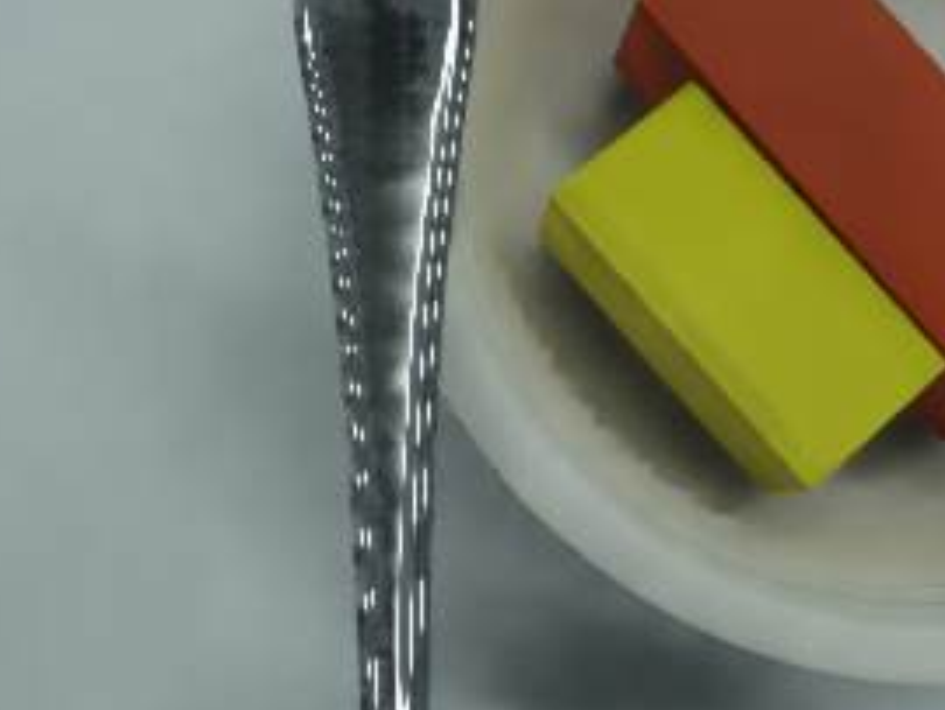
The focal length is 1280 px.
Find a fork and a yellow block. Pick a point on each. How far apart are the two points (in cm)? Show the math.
Fork: at (407, 57), depth ~ 15.0 cm
Yellow block: at (736, 267), depth ~ 19.7 cm
Offset across the image ~ 5.4 cm
Depth offset = 19.7 - 15.0 = 4.7 cm
Straight-line distance = sqrt(offset across the image**2 + depth offset**2) = sqrt(5.4**2 + 4.7**2) = 7.2 cm
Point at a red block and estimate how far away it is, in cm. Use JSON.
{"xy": [838, 99], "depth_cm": 19.9}
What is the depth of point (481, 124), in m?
0.20
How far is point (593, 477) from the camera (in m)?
0.18
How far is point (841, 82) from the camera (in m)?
0.20
